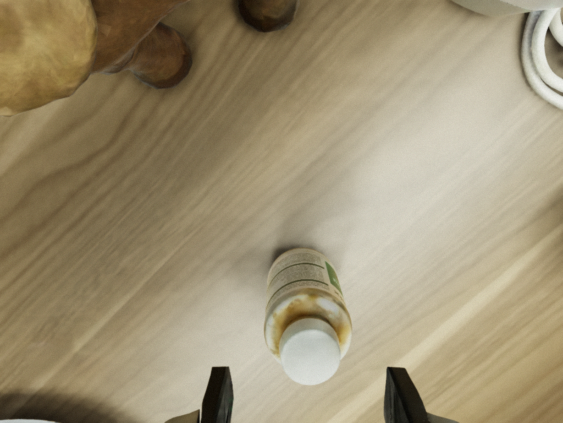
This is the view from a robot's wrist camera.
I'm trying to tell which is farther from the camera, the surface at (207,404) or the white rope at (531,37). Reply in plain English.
I think the white rope at (531,37).

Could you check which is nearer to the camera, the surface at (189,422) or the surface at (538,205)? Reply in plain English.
Going with the surface at (189,422).

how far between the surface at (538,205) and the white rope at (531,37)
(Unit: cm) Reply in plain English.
The distance is about 9.7 centimetres.

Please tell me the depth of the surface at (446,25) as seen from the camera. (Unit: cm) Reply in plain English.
27.1 centimetres from the camera.

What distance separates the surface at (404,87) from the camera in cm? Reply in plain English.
That's 27.9 centimetres.

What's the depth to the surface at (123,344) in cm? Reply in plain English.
Roughly 31.8 centimetres from the viewpoint.

